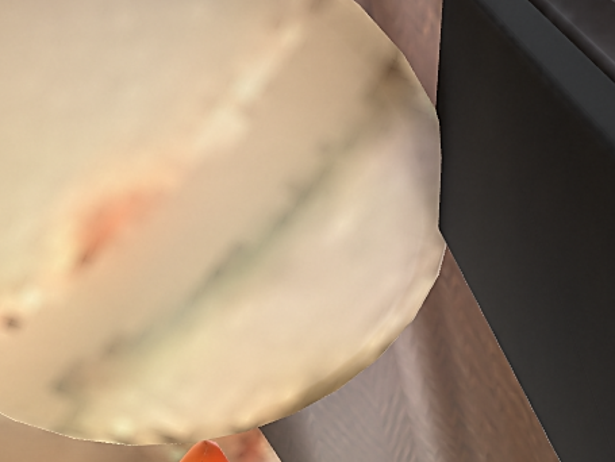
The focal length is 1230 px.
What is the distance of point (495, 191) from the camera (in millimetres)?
76

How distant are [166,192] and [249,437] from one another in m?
0.049

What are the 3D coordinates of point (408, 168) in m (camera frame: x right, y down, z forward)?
(0.007, -0.004, 0.088)

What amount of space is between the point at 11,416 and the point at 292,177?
28mm

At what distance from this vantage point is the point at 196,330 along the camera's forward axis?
9.0 cm

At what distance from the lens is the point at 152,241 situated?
0.285 feet

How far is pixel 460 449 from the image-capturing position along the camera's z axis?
5.91 inches

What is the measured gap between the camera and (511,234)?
2.88 inches

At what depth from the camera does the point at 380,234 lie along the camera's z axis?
0.090 meters

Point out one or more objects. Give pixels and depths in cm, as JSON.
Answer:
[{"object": "vegetable slice", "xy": [119, 266], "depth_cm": 8.7}]

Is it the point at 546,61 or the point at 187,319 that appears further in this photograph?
the point at 187,319

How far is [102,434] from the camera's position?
9.3 centimetres

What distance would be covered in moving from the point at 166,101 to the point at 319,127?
1.1 centimetres

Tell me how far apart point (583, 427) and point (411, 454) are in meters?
0.088

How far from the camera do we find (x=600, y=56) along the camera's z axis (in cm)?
6.7

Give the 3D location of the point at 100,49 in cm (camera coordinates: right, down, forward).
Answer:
(-1.4, -1.2, 8.0)
